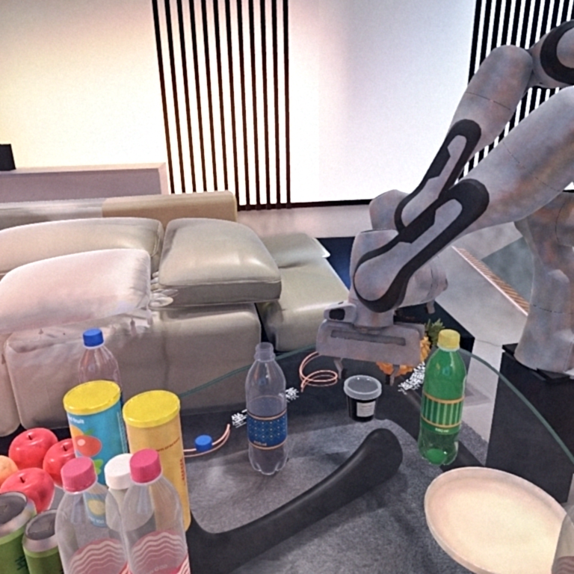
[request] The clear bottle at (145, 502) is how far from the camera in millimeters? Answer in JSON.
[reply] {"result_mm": 476}
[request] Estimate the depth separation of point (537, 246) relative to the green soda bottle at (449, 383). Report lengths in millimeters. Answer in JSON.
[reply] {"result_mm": 308}
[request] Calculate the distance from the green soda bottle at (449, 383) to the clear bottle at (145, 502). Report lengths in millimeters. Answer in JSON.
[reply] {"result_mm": 467}
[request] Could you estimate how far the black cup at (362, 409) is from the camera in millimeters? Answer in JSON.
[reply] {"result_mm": 884}
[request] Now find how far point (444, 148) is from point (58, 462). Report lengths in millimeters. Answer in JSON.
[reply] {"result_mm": 886}
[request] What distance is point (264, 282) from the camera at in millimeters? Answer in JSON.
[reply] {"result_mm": 1429}
